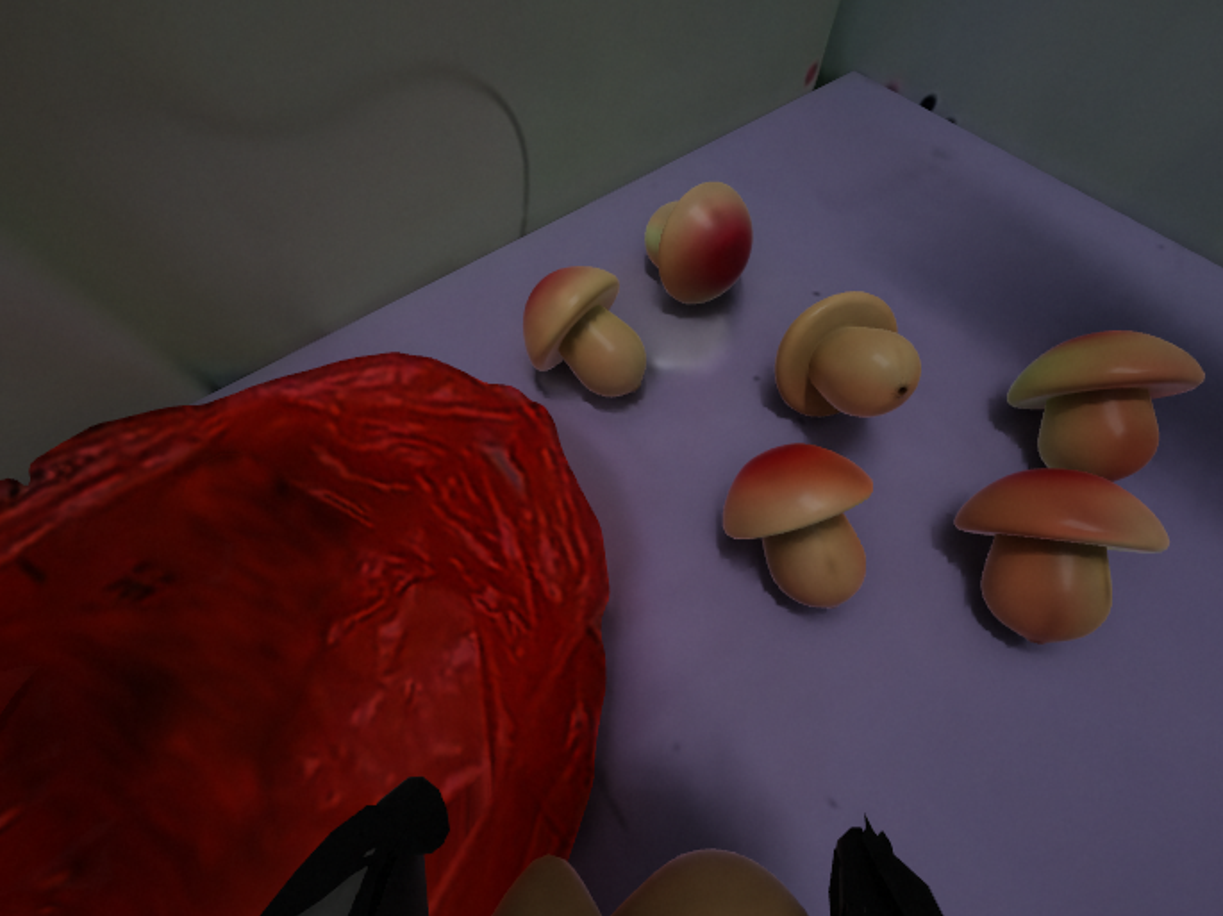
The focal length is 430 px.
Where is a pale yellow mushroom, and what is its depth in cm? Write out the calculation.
Pixel: (823, 349)
Opposite edges: (848, 291), (848, 414)
Apparent span = 414 - 291 = 123 px
Actual span: about 6.3 cm
Depth = focal length * actual span / apparent span = 430 * 6.3 / 123 = 22.0 cm
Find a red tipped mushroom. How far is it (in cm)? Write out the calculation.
Pixel: (695, 247)
Opposite edges: (657, 265), (751, 218)
Apparent span = sqrt((751 - 657)^2 + (265 - 218)^2) = 105 px
Actual span: about 6.0 cm
Depth = focal length * actual span / apparent span = 430 * 6.0 / 105 = 24.6 cm
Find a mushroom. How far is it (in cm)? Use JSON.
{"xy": [1063, 577], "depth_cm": 17.9}
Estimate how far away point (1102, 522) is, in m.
0.167
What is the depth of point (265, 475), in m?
0.216
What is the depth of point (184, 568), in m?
0.212
